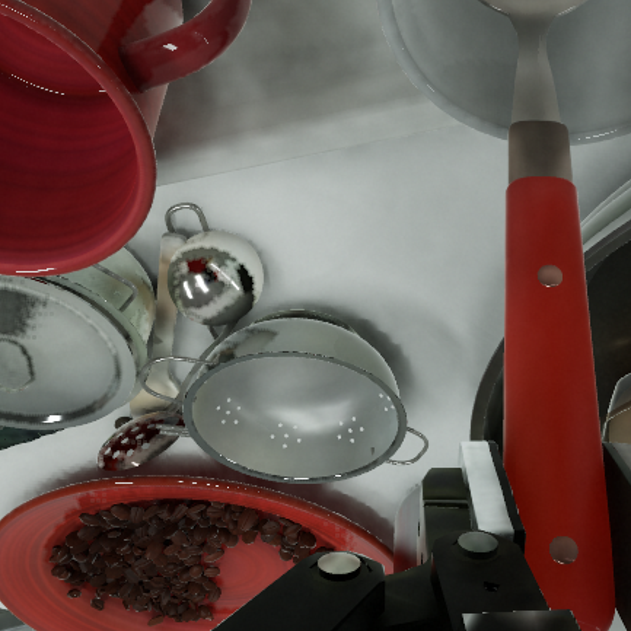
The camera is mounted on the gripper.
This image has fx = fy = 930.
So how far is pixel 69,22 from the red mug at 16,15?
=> 0.6 in
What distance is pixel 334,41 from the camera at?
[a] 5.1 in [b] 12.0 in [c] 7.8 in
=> [b]
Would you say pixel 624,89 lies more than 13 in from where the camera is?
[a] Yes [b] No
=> [b]
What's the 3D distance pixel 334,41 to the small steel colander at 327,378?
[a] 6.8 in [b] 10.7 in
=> [a]
